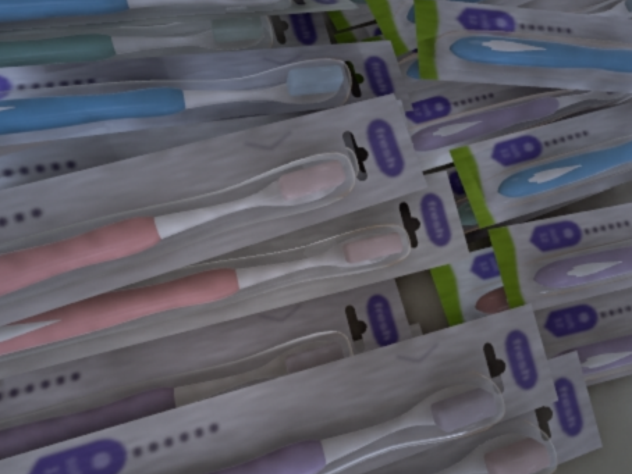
Tell me the distance between the camera and the pink toothbrush packet at 375,235. I need it in millimeters. Format: JSON
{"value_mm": 135}
The pink toothbrush packet at 375,235 from the spot at 49,453, distance? I need it in millimeters. Format: JSON
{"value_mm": 142}
How far from the spot at 418,38 is the spot at 433,352? I need it in millimeters. Format: JSON
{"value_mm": 156}
Which sits further from the lens, the spot at 553,369 or the spot at 32,193? Format: JSON
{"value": "spot at 553,369"}
Need depth of the spot at 433,352 from the camera. I need it in millimeters. Format: JSON
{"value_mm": 142}
Which is the more faraway one, the spot at 49,453 or the spot at 404,92? Format: JSON
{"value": "spot at 404,92"}
Guess how far the spot at 418,38 is from the lens. I need it in millimeters. Format: JSON
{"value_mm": 170}
I want to know how far the spot at 572,323 is from the camera. I need it in millimeters. Format: JSON
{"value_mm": 182}
